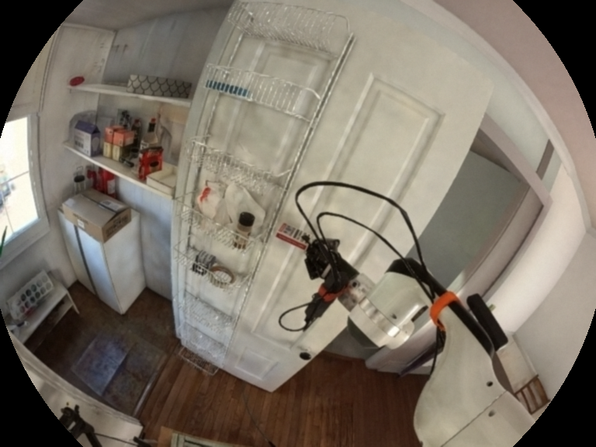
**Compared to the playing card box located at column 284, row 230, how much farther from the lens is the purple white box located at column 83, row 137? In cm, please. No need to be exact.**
roughly 13 centimeters

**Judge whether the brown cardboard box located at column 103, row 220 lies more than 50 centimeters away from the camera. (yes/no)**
yes

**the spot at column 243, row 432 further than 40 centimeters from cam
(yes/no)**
yes

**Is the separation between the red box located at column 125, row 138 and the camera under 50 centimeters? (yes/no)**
no

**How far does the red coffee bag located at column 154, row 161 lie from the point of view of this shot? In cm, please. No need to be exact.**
roughly 81 centimeters

